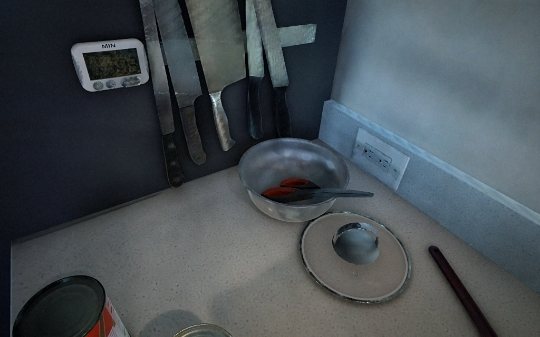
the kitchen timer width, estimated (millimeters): 59
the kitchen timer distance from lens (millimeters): 396
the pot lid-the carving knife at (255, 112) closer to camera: pot lid
